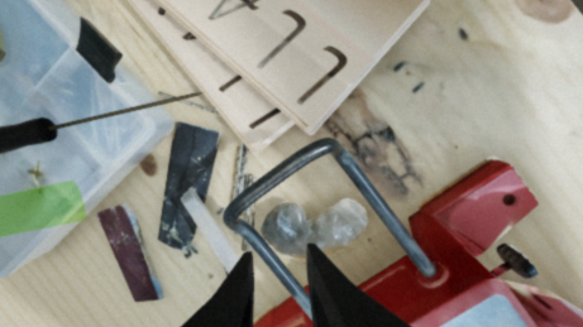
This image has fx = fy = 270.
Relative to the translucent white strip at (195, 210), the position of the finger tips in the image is lower.
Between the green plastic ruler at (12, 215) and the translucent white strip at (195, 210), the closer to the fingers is the translucent white strip.
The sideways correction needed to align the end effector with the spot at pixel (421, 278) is 9.6 cm to the right.
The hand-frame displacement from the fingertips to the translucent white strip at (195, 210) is 7.1 cm to the left, 5.5 cm down and 11.9 cm forward.
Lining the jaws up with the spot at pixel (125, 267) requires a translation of 14.6 cm to the left and 12.2 cm down.
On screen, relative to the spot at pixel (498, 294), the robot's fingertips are higher.
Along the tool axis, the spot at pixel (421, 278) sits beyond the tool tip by 4.9 cm.
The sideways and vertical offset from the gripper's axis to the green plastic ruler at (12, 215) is 21.4 cm to the left and 4.7 cm down.
